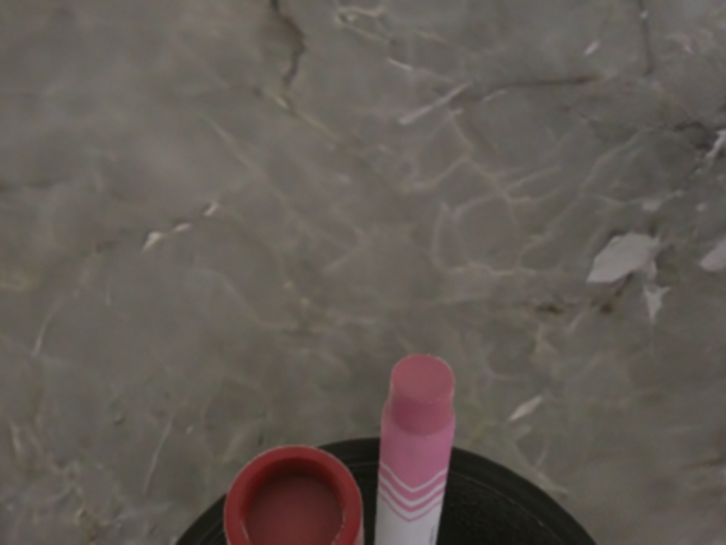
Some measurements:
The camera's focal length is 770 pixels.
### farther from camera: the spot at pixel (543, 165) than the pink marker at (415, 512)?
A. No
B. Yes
B. Yes

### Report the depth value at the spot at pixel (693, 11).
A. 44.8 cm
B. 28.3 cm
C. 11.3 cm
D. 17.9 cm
B. 28.3 cm

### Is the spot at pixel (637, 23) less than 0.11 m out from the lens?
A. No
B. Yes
A. No

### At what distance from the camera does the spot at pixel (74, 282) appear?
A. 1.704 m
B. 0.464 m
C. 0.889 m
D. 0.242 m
D. 0.242 m

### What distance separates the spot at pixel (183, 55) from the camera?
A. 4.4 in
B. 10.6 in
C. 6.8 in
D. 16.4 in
B. 10.6 in

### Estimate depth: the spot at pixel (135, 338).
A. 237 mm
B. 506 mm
A. 237 mm

